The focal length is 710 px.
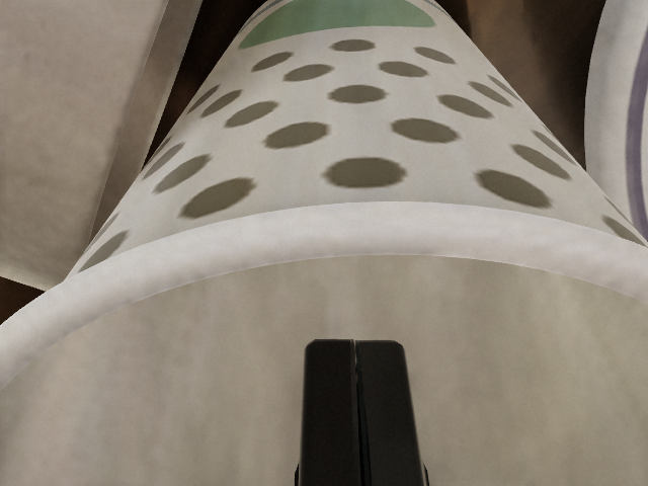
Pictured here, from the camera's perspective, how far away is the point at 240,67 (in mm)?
101

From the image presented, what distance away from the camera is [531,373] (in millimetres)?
120

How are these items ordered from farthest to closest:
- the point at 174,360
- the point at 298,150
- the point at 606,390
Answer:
the point at 174,360 > the point at 606,390 > the point at 298,150

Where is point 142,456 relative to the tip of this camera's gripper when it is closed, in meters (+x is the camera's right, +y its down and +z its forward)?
(-0.032, 0.012, 0.005)

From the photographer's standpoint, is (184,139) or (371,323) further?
(371,323)

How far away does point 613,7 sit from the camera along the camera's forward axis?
11.6 cm

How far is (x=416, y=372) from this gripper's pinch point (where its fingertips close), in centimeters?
3.8

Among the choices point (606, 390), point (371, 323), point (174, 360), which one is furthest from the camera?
point (371, 323)

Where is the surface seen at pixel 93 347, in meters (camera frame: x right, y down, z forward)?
(-0.033, 0.015, 0.100)

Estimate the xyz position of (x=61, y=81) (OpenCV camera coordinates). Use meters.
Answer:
(-0.029, -0.018, 0.078)

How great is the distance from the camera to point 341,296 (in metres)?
0.158

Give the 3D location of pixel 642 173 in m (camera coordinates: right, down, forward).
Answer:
(0.057, -0.012, 0.127)

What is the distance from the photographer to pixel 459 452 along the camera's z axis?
0.402 feet

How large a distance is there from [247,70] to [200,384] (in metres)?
0.058

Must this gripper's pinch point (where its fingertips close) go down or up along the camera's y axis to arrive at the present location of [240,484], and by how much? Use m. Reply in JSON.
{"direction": "down", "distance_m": 0.020}

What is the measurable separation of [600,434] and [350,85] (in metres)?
0.063

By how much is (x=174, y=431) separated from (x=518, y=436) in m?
0.057

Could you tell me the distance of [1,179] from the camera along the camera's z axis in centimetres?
8.4

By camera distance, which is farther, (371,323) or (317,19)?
(371,323)

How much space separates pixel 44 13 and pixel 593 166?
9.7 cm

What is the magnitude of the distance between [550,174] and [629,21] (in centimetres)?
6.2

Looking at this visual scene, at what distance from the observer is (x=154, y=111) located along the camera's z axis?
6.05 inches

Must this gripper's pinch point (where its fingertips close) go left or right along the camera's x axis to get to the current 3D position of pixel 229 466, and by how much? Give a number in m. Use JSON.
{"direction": "left", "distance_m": 0.020}

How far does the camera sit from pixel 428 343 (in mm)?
142

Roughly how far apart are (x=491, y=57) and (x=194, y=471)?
4.20 inches

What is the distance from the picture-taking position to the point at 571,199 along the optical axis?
0.203 ft

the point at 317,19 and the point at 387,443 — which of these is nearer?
the point at 387,443
